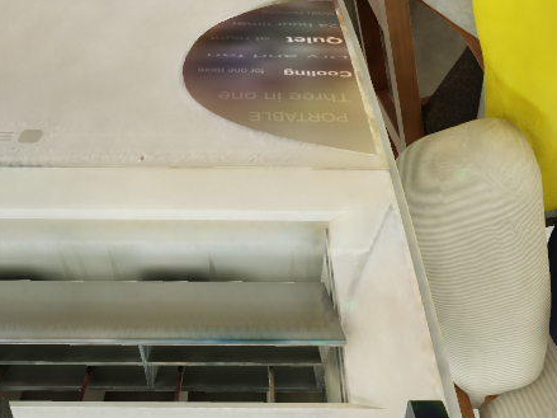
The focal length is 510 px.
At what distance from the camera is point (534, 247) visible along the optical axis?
39.8cm

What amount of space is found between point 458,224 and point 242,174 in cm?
16.2

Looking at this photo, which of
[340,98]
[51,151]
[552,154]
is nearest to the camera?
[51,151]

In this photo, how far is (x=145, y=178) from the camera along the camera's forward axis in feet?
0.892

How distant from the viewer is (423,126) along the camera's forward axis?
668 millimetres

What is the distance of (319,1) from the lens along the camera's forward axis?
44.9cm

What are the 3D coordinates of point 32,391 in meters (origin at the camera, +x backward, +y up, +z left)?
(-0.255, -0.095, 0.128)

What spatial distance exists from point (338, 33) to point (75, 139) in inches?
8.61

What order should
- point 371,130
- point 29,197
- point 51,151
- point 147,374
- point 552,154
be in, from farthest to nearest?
1. point 552,154
2. point 371,130
3. point 51,151
4. point 29,197
5. point 147,374

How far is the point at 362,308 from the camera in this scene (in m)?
0.227

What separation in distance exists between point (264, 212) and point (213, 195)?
0.029 metres

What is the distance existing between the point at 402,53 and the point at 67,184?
1.493ft

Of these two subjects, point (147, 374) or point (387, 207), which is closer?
point (147, 374)

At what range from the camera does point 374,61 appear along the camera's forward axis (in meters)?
0.903

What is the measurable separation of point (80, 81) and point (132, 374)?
0.199m

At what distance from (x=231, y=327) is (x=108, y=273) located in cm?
10.5

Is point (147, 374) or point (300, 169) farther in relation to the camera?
point (300, 169)

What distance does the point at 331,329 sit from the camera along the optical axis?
21.1 cm

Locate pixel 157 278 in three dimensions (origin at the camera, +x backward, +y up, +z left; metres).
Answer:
(-0.285, -0.040, 0.069)

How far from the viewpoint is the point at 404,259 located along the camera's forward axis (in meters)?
0.244

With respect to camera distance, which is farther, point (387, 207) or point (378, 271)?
point (387, 207)

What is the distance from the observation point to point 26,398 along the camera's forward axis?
0.825 feet

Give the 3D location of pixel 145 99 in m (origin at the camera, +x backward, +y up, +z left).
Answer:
(-0.322, 0.070, 0.085)
